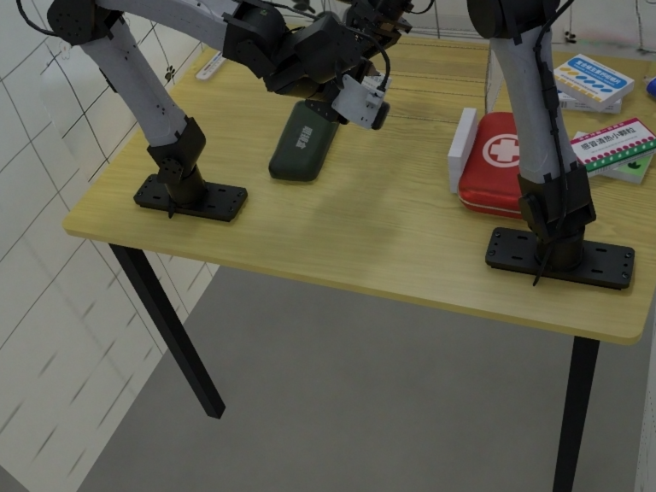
Q1. What's the camera-distance offset of the dark green glasses case at [301, 132] beyond point [297, 59]?
A1. 12.9 inches

Q2. Between point [526, 166] and the white thermometer strip at [203, 71], which is further from where the shot was taken?
A2. the white thermometer strip at [203, 71]

Q3. Report the depth difference of point [559, 79] with respect to point [126, 79].
A3. 8.0 inches

Q4. Point [304, 179] nearer to the lens than point [323, 37]?
A4. no

Q5. What's the camera depth reading for point [82, 36]?
A5. 39.5 inches

Q6. Please give distance of the dark green glasses case at [301, 132] from the white thermometer strip at [203, 71].
A6. 14.3 inches

Q7. How far do you reckon point [559, 79] is from point [297, 59]?
A7. 21.1 inches

